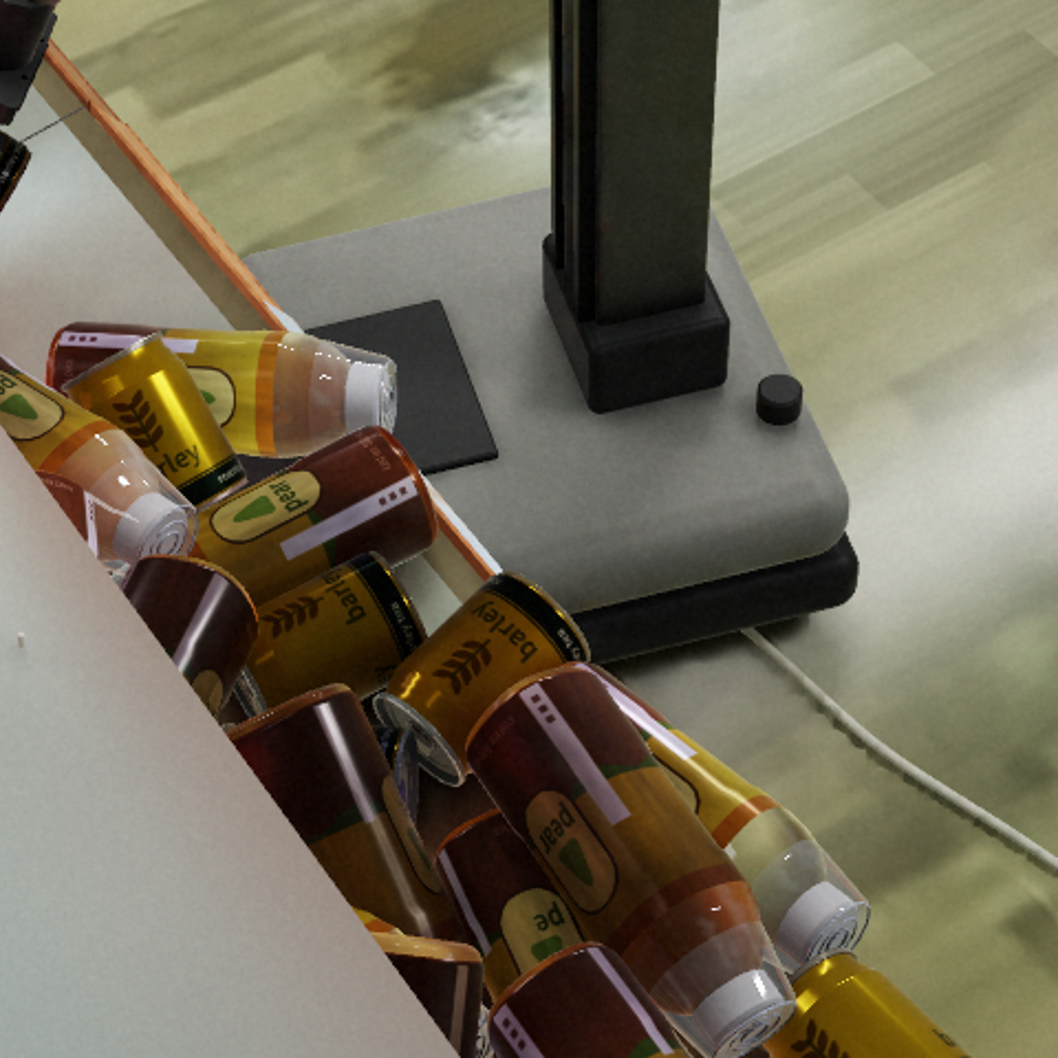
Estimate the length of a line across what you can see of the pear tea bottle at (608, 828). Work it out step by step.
True span: about 19.1 cm
Edge pixels: (507, 689), (764, 1041)
Span in the image = sqrt((764 - 507)^2 + (1041 - 689)^2) = 436 px
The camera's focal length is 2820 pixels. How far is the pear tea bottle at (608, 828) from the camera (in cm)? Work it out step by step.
Depth = focal length * true span / span in the image = 2820 * 19.1 / 436 = 123.5 cm
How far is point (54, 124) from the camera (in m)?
1.735
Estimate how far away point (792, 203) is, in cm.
292.3
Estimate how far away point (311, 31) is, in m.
3.164
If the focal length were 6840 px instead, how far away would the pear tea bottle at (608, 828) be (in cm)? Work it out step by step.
Depth = focal length * true span / span in the image = 6840 * 19.1 / 436 = 299.6 cm
